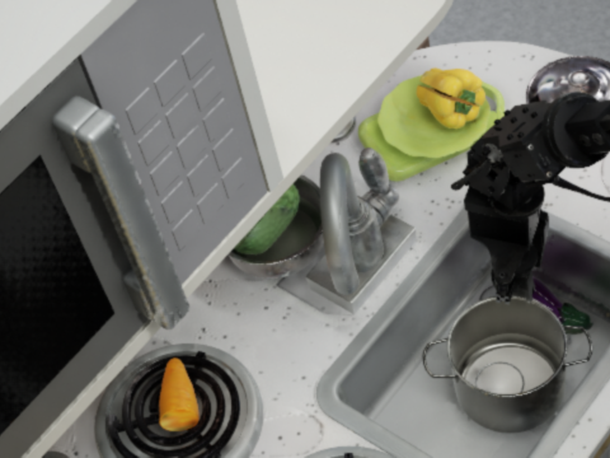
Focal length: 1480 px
the point at (x=299, y=78) observed depth	97 cm
more distant: the yellow bell pepper @ (x=442, y=83) or the point at (x=229, y=141)	the yellow bell pepper @ (x=442, y=83)
camera depth of the pot @ (x=484, y=333)	123 cm
the point at (x=298, y=383) depth from viewpoint	117 cm
depth excess of the point at (x=317, y=249) over the tap spout @ (x=338, y=171)	17 cm
the pot @ (x=484, y=333)–the tap spout @ (x=338, y=171) distance	25 cm
line length the point at (x=478, y=90) to the yellow bell pepper @ (x=442, y=83)	4 cm
depth to the point at (x=55, y=286)	78 cm
